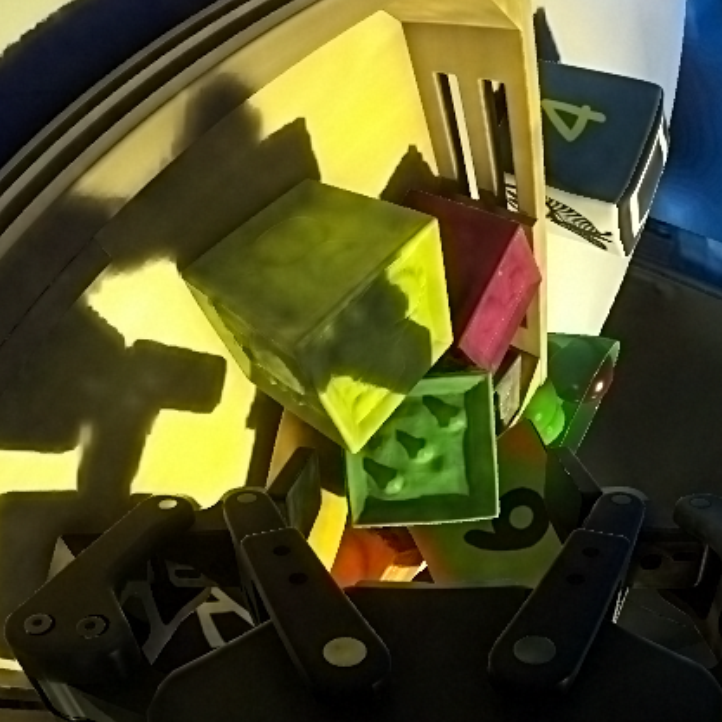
Operator: Compute the depth of the yellow-green block at x=310, y=336 in camera coordinates.
Robot: about 4.2 inches
Operator: Can you tell how far the spot at pixel x=161, y=575 is from the camera?
Robot: about 4.3 inches
Operator: Out of the spot at pixel x=388, y=51 and the spot at pixel x=620, y=130, which one is the farther away?
Robot: the spot at pixel x=620, y=130
Operator: Give me the range from the camera to the spot at pixel x=236, y=51.
Robot: about 2.6 inches
Operator: Is the camera more than 1 inch away from the spot at pixel x=33, y=4? Write 1 for yes and 0 for no.
Robot: 1
Operator: Report the point-to-point distance between the spot at pixel x=620, y=130 and the spot at pixel x=236, y=51.
Robot: about 8.0 inches
